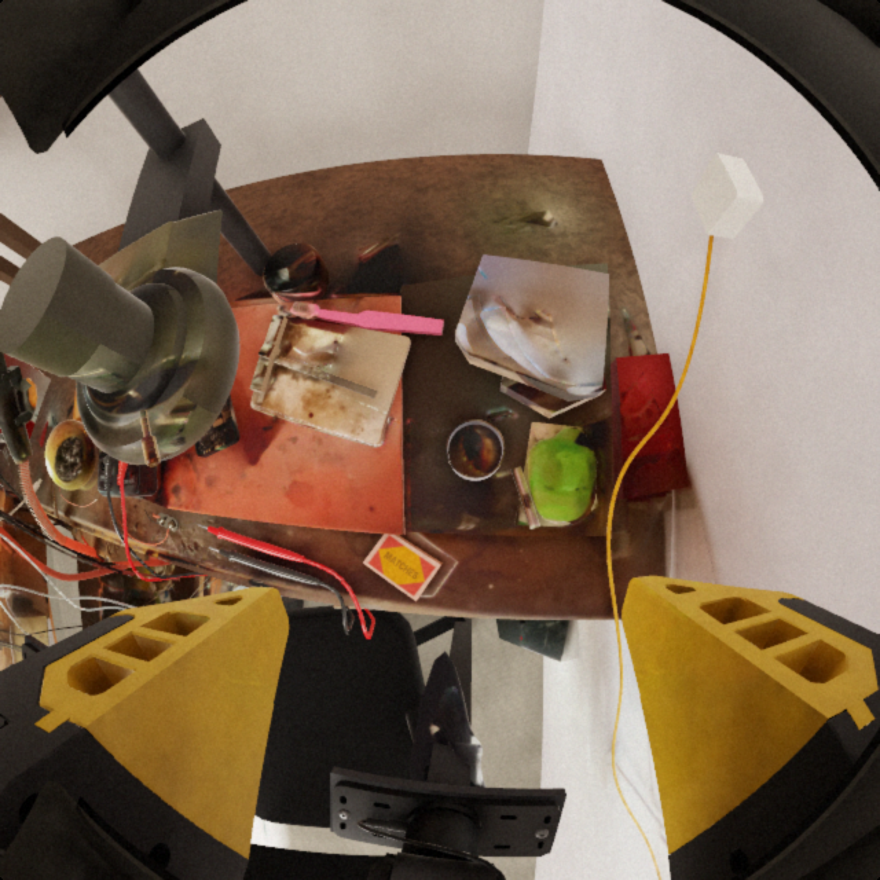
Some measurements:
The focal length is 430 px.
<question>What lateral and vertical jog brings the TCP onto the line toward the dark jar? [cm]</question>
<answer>15 to the left, 8 up</answer>
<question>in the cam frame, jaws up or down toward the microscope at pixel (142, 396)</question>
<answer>up</answer>
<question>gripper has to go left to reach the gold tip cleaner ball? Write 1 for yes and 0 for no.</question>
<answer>1</answer>
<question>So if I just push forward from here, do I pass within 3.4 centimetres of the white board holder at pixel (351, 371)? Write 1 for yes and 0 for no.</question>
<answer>0</answer>
